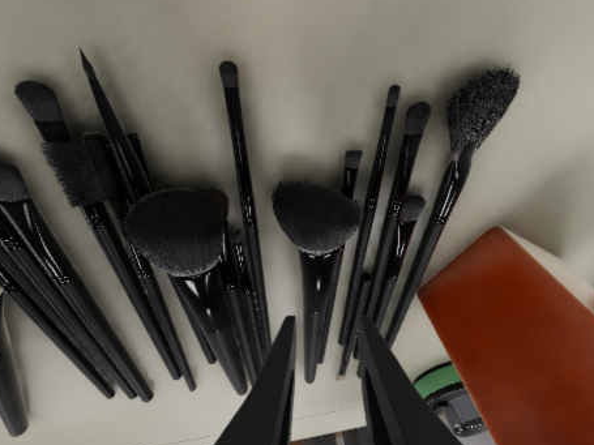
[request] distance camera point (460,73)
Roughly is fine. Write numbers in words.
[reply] Three inches
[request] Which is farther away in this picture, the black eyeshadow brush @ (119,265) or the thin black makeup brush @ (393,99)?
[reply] The black eyeshadow brush
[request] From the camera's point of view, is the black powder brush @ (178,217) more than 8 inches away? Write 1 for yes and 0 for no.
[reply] 0
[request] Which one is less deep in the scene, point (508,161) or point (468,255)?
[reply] Point (508,161)
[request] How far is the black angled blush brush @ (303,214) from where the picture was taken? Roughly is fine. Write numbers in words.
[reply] Four inches
